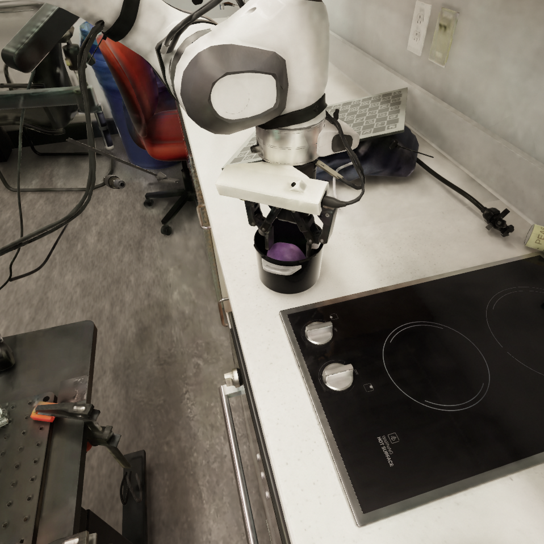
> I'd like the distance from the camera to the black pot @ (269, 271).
~575 mm
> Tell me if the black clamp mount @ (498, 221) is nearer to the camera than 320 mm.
no
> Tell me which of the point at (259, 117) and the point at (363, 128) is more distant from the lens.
the point at (363, 128)
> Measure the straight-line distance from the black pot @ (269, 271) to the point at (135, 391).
~1145 mm
